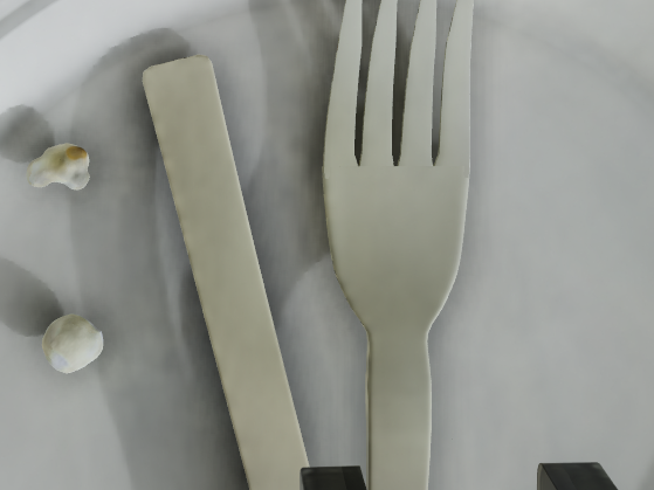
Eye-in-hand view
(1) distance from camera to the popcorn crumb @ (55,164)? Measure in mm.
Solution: about 224 mm
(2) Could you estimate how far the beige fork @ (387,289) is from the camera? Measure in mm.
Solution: about 234 mm
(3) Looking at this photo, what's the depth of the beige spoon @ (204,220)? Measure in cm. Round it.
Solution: about 23 cm
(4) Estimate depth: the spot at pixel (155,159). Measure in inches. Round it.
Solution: about 9 in
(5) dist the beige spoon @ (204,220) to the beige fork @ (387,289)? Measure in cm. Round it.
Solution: about 3 cm
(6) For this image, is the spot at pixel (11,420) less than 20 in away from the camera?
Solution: yes
